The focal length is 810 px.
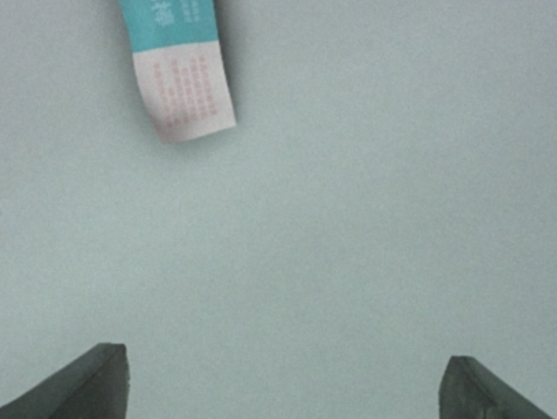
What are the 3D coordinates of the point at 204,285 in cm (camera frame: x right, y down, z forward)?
(-2.2, 2.3, 24.6)

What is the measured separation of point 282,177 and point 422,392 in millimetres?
79

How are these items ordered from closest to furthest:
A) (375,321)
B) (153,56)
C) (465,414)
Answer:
(465,414) < (153,56) < (375,321)

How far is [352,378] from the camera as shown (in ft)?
0.822

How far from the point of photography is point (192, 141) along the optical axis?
0.241 metres

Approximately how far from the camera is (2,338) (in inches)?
9.75

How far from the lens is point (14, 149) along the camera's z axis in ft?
0.788

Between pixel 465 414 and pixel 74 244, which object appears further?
pixel 74 244

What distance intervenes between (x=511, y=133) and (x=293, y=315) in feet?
0.277

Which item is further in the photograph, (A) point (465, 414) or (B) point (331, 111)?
(B) point (331, 111)

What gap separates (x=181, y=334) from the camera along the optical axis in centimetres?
24.8

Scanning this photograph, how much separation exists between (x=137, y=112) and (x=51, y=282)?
58 millimetres

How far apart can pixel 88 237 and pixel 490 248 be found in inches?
4.77

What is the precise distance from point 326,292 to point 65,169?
8.7 centimetres

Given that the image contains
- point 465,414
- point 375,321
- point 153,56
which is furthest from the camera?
point 375,321

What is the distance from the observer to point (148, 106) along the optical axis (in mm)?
230

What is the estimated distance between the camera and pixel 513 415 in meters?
0.110

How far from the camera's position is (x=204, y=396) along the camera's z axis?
251mm

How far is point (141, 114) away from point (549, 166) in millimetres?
122

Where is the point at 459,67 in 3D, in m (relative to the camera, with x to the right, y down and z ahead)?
(0.053, -0.041, 0.239)

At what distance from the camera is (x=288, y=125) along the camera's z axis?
0.789ft

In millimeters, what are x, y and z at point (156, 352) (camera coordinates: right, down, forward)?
(-37, 44, 249)
